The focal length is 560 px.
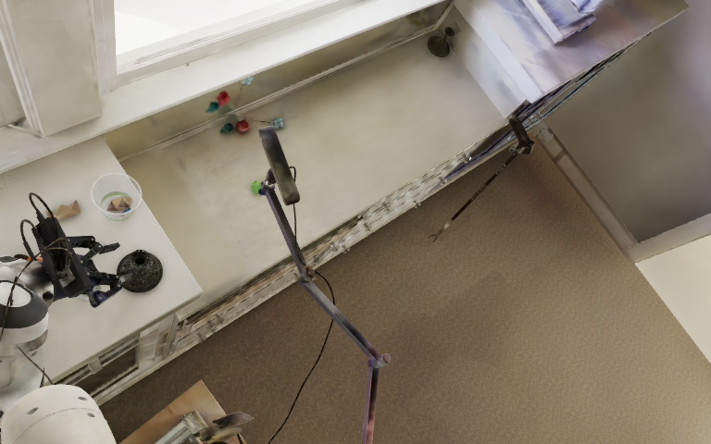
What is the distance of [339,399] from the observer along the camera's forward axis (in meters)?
2.368

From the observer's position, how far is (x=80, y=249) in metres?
1.206

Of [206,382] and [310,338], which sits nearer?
[206,382]

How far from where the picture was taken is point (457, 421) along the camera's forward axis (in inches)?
99.04

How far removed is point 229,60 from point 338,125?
19.16 inches

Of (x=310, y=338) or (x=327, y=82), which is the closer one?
(x=327, y=82)

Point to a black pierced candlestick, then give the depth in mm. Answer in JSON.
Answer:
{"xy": [140, 259], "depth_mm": 1182}

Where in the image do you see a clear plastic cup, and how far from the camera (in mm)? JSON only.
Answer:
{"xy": [113, 184], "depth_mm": 1206}

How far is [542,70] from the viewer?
192.5cm

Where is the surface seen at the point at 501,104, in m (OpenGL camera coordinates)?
(0.536, 0.431, -2.068)

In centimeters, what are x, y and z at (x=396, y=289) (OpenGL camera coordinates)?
(19.4, -32.1, -264.9)

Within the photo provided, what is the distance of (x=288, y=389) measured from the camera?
231.0cm

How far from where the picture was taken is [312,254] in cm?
182.4

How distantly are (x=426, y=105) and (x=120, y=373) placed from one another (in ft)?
4.495

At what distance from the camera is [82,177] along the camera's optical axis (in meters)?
1.264

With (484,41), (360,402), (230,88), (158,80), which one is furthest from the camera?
(360,402)

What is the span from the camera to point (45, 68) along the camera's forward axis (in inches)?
39.71

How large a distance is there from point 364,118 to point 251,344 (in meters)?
1.071

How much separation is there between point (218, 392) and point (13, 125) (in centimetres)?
136.8
